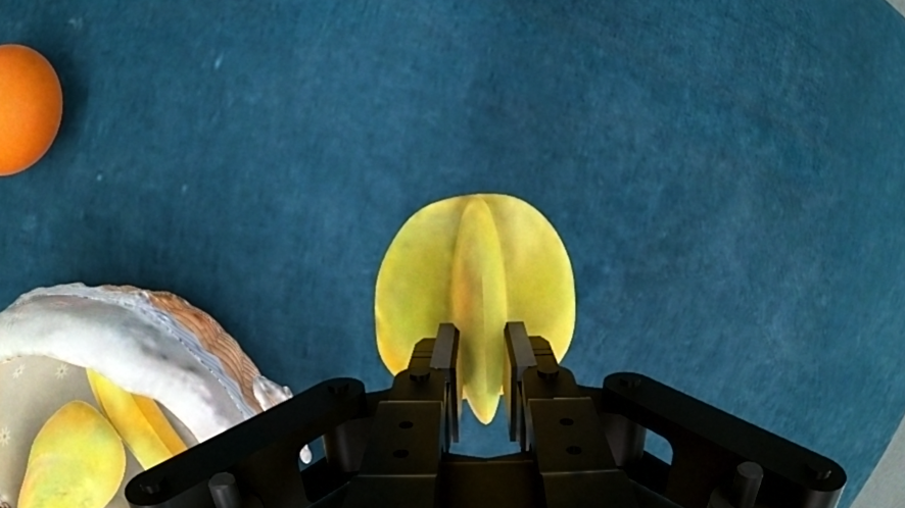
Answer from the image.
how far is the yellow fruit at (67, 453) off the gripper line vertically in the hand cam down: 88 mm
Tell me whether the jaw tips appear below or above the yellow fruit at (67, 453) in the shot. above
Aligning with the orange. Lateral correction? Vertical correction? left: 247 mm / up: 125 mm
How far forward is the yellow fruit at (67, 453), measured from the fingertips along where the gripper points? roughly 42 mm
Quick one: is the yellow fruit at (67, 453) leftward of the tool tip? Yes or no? yes
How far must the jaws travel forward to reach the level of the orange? roughly 48 mm
